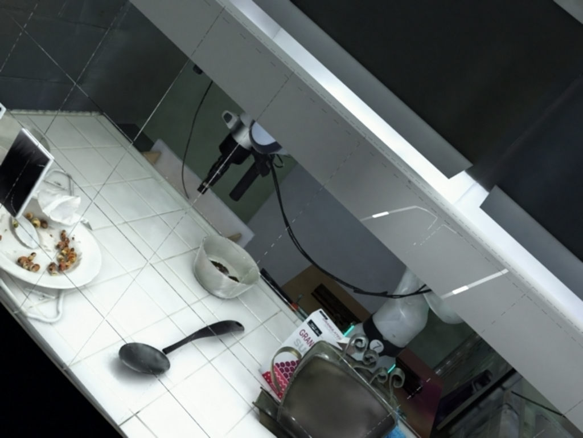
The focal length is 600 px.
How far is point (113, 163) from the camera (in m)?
1.37
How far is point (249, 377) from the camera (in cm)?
109.9
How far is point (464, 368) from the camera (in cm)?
268.0
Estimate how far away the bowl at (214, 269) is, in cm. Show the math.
Real size ≈ 13.0 cm
Edge pixels: (201, 245), (246, 290)
Size in pixels = √((246 − 201)² + (290 − 245)²) = 64 px
Depth = focal length × real size ÷ size in pixels = 600 × 13.0 ÷ 64 = 121.9 cm
